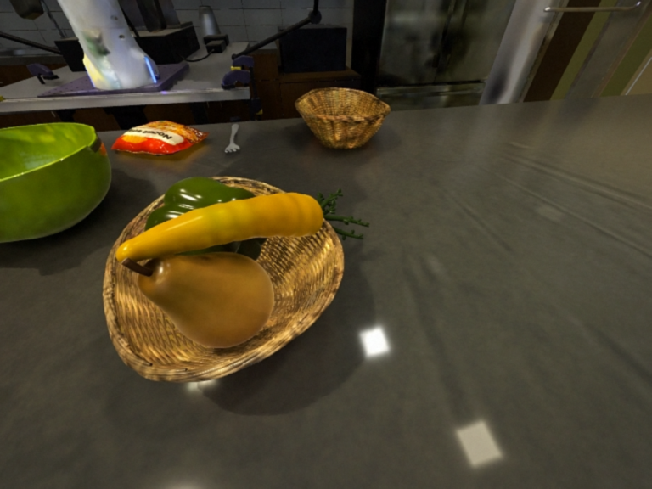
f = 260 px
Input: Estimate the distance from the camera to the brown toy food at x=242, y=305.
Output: 159 millimeters from the camera.
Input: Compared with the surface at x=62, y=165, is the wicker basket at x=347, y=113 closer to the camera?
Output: no
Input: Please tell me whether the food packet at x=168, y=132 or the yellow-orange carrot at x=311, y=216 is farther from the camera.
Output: The food packet is the more distant one.
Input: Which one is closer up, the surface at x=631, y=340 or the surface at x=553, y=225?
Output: Going with the surface at x=631, y=340.
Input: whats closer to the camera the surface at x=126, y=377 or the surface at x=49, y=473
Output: That would be the surface at x=49, y=473.
